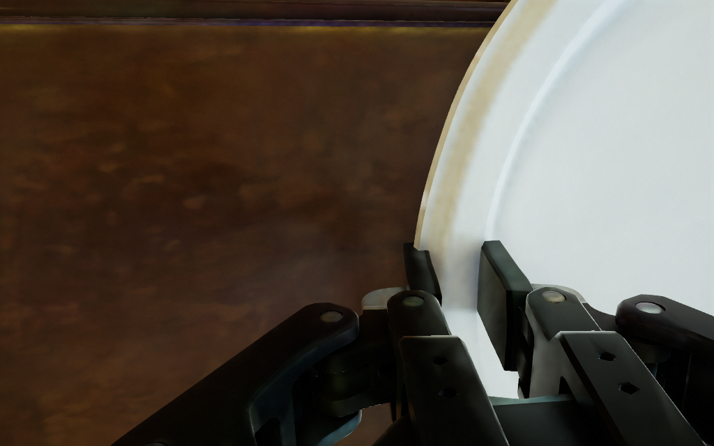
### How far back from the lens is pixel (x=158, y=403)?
18.0 cm

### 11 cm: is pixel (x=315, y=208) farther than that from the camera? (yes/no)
yes

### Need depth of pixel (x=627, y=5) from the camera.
17.4 cm

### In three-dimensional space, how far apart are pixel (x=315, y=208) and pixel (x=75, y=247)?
7.1 cm

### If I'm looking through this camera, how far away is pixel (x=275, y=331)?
11.3 cm

